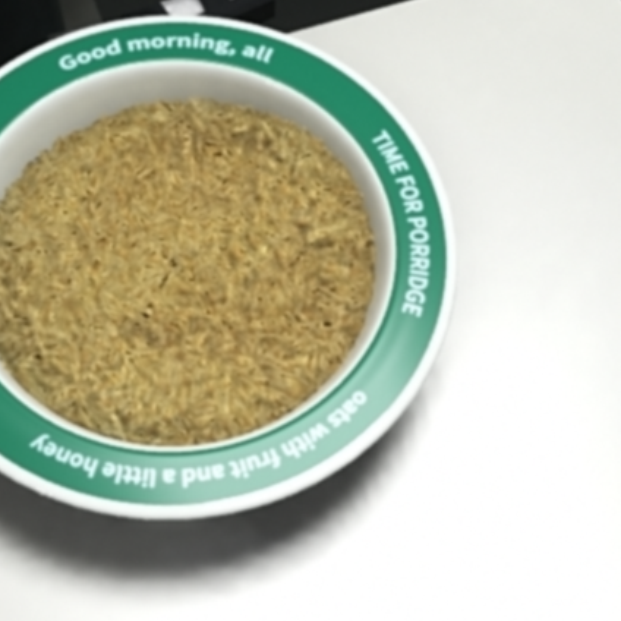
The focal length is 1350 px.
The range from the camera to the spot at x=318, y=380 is 16 in.
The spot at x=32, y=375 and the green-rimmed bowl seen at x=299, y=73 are 5 in apart.
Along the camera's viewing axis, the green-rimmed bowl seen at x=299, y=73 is 17 in out.
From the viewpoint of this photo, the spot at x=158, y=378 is 15 in away.
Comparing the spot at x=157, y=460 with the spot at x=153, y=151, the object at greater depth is the spot at x=153, y=151.
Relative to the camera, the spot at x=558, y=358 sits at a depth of 17 in.
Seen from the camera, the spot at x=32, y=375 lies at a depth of 15 in.
